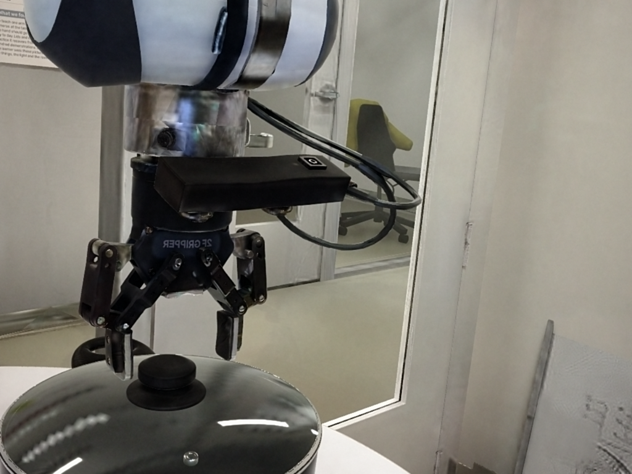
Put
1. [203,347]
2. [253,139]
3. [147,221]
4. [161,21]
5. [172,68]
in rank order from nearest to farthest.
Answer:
[161,21] < [172,68] < [147,221] < [253,139] < [203,347]

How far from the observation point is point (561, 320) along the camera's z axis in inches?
74.70

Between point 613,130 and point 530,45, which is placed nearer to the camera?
point 613,130

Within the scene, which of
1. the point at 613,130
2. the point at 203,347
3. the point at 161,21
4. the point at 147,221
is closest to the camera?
the point at 161,21

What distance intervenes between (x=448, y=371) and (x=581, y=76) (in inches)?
31.68

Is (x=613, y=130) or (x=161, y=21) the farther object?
(x=613, y=130)

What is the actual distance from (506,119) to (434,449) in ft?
2.894

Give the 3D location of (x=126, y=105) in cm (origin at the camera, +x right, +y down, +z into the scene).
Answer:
(-13.3, -9.2, 54.3)

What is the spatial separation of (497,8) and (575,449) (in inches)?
42.12

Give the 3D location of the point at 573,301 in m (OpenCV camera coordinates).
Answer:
(0.620, 0.156, 1.871)

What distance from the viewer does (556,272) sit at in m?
1.895

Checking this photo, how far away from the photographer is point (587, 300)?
184.4 centimetres

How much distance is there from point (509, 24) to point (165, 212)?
5.056 ft

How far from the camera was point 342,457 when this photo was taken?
31.88 inches

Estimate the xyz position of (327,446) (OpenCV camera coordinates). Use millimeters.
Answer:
(12, 224, 830)

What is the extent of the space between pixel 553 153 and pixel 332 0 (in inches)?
60.01

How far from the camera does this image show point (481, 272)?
2035 mm

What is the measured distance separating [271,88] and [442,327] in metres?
1.546

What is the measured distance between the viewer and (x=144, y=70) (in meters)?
0.427

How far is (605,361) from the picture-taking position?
5.981 feet

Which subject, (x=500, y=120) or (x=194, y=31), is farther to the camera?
(x=500, y=120)

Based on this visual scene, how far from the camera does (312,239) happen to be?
25.42 inches

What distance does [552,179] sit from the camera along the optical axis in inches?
74.05
